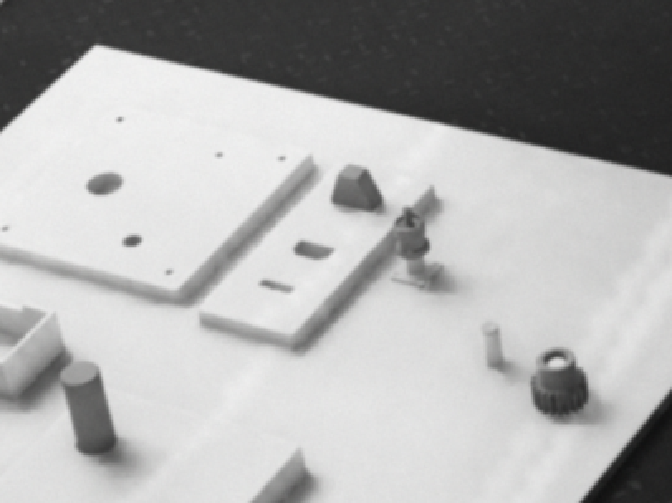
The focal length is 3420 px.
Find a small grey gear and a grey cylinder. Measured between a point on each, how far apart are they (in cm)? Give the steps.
Small grey gear: pixel (570, 379), depth ≈ 137.0 cm
Grey cylinder: pixel (95, 424), depth ≈ 137.1 cm
Difference across the image ≈ 19.1 cm
Depth difference = 137.1 − 137.0 = 0.1 cm
Total distance = √(difference across the image² + depth difference²) = √(19.1² + 0.1²) = 19.1 cm
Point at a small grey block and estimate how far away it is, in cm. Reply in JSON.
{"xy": [353, 196], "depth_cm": 148.6}
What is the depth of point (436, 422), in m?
1.385
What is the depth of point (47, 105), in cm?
160.8
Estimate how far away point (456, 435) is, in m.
1.377
